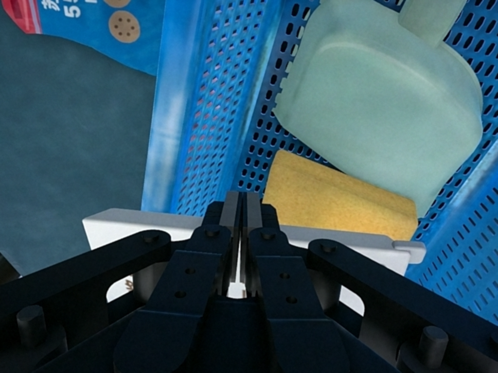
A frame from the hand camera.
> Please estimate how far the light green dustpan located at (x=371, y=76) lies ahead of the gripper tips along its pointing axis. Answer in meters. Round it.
0.09 meters
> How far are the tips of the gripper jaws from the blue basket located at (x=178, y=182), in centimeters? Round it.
7 centimeters
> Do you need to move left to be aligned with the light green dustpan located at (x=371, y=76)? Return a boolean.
False
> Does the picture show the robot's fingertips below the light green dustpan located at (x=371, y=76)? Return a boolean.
True
